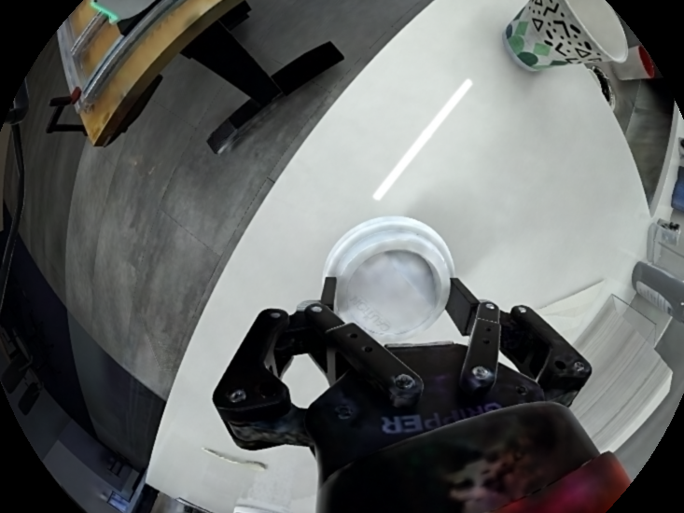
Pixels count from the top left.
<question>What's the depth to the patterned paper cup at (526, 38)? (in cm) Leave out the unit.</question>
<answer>11.7</answer>
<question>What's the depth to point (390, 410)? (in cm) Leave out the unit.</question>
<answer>6.2</answer>
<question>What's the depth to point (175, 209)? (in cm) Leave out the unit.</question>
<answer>108.3</answer>
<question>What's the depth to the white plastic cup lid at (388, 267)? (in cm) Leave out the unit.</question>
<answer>14.6</answer>
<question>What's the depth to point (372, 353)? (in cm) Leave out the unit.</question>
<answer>7.8</answer>
